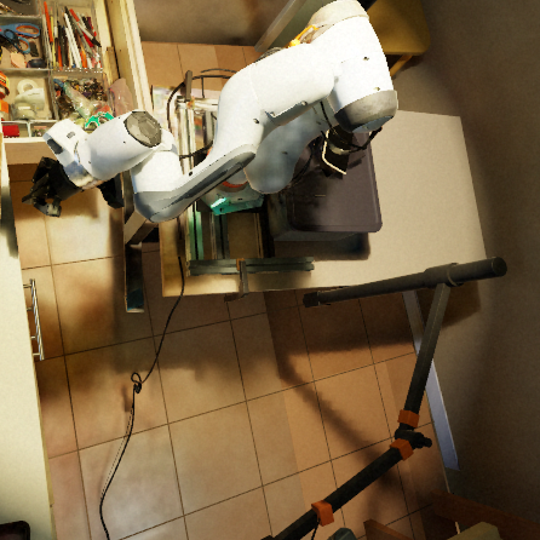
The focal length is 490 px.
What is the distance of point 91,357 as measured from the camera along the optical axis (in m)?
1.95

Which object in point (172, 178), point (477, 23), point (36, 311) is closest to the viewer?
point (172, 178)

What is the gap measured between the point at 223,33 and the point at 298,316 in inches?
55.96

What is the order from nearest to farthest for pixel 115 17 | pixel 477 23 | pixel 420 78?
pixel 115 17, pixel 477 23, pixel 420 78

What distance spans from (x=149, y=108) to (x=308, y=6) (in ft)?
4.39

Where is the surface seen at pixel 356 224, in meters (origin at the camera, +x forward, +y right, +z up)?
(1.400, 0.241, 0.130)

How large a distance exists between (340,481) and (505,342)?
3.162 ft

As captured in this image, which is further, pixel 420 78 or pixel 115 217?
pixel 420 78

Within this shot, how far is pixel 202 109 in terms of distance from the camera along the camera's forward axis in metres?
1.42

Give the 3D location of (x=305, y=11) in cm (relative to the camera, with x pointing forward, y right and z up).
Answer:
(226.9, 16.8, 122.1)

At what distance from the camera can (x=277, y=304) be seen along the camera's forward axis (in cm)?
235.9

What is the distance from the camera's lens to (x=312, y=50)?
72.8cm

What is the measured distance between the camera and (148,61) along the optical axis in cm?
224.0

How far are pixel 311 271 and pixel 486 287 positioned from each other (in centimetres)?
108.6

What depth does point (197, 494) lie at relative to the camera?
2069mm

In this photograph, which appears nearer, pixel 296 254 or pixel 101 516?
pixel 296 254

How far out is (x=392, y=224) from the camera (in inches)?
67.12

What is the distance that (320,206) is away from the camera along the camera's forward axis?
1357 mm

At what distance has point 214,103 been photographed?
143.7 cm

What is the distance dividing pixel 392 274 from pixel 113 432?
1.23 meters

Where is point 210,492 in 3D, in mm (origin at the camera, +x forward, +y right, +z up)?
(2093, -250, -908)

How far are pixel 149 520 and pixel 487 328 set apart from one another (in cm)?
163.0
